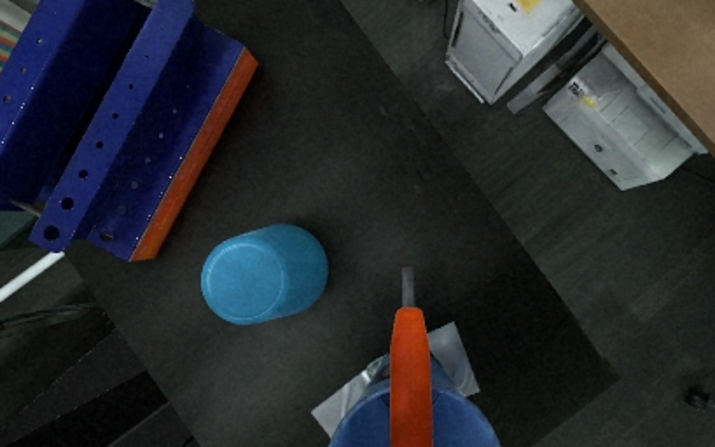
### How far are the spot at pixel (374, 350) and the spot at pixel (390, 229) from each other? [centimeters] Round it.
~10 centimeters

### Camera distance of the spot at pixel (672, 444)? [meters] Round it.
~1.16 meters

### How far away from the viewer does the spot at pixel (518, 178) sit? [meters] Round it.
~1.26 meters

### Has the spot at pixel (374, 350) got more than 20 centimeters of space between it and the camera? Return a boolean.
True

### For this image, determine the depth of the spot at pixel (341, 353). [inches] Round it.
~13 inches

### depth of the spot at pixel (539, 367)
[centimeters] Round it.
~31 centimeters

